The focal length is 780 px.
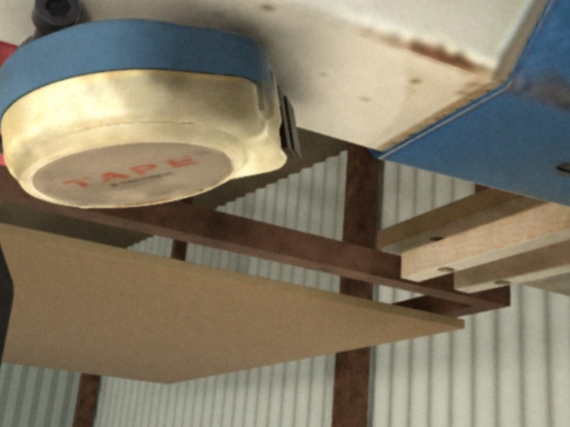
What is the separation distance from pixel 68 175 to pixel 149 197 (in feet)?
0.101

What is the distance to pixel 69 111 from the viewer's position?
165 millimetres

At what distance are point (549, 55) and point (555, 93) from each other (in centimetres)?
1.2

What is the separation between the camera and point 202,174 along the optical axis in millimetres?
198

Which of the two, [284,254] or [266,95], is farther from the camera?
[284,254]

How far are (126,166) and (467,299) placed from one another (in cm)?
124.7

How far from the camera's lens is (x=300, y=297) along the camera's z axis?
1364 mm

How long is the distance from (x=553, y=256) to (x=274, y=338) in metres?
1.311

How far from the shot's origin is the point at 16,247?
3.934 feet

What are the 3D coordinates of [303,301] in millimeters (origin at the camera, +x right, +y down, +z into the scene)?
(32, 158, 1396)

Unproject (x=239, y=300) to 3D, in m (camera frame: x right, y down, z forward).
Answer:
(-0.083, 0.160, 1.429)

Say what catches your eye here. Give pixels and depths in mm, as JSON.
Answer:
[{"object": "tape measure", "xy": [71, 119], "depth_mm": 165}]

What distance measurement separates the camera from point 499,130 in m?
0.227

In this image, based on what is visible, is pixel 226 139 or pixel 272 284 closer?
pixel 226 139

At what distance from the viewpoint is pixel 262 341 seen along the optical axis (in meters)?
1.828

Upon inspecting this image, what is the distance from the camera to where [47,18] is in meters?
0.173

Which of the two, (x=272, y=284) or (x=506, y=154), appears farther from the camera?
(x=272, y=284)

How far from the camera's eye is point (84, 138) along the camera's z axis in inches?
6.53
